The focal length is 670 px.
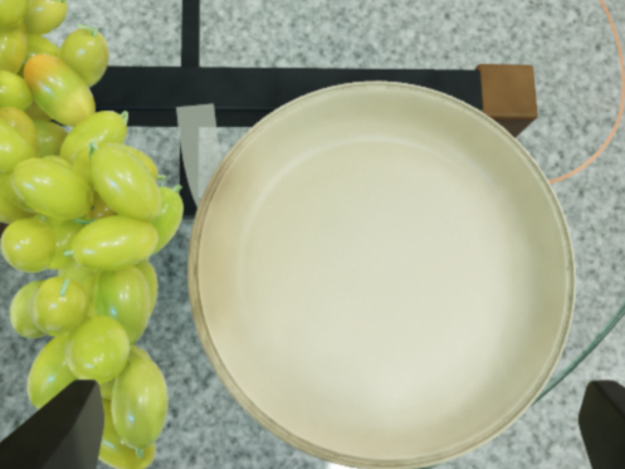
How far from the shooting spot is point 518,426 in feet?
2.412

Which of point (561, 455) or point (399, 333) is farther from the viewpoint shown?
point (561, 455)

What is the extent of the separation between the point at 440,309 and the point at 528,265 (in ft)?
0.174

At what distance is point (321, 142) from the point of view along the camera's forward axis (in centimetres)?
37.3

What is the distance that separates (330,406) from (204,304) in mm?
84

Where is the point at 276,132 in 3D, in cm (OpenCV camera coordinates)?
(-1.9, -5.2, 35.0)

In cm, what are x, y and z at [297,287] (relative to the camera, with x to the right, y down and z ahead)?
(-0.8, 2.8, 35.5)

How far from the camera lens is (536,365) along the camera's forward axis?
0.333 meters

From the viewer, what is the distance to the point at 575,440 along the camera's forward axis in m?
0.738

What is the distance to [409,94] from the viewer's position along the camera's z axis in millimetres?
354

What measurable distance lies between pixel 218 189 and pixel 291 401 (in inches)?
4.42

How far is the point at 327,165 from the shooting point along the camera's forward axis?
1.222 feet

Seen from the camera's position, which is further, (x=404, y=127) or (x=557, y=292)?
(x=404, y=127)

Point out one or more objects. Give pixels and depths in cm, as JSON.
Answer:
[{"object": "cream plate", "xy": [377, 298], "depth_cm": 35.8}]

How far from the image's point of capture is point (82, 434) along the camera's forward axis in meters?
0.106

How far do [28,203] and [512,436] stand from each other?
627 millimetres

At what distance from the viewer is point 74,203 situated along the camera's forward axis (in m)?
0.252

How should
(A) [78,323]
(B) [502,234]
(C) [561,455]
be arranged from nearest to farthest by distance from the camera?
(A) [78,323] < (B) [502,234] < (C) [561,455]
